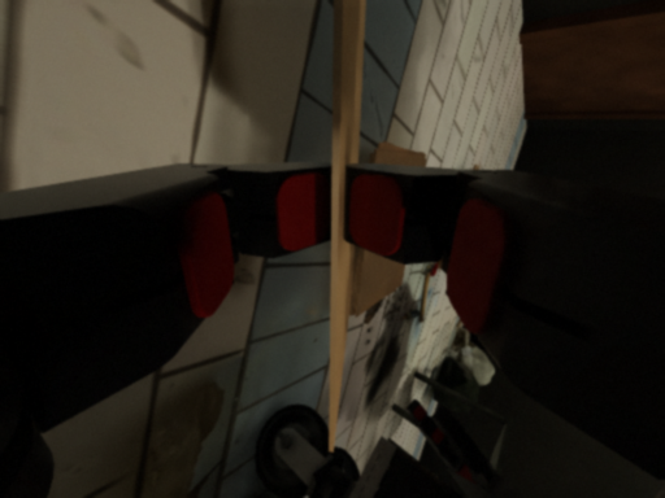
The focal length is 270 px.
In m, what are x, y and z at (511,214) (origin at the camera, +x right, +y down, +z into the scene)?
(0.040, -0.008, 0.061)

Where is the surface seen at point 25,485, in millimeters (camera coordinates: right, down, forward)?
(-45, 34, 40)

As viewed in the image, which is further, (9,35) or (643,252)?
(9,35)

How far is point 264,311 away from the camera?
452 millimetres

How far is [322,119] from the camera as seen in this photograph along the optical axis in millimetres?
438

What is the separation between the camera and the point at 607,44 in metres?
1.211

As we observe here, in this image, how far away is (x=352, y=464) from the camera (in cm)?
71.0

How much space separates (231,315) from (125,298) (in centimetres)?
36.7

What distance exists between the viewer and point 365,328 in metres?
0.797

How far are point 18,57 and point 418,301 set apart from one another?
1183 mm

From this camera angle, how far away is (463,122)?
972 mm

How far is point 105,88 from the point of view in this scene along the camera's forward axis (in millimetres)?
232

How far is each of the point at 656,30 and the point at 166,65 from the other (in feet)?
5.939

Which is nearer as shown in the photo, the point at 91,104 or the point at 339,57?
the point at 339,57

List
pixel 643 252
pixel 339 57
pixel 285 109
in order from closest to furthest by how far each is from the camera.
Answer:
pixel 643 252 → pixel 339 57 → pixel 285 109

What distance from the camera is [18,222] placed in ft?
0.141

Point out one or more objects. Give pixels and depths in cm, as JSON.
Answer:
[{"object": "tan board", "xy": [337, 191], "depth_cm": 11.1}]

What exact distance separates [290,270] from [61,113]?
32.8cm
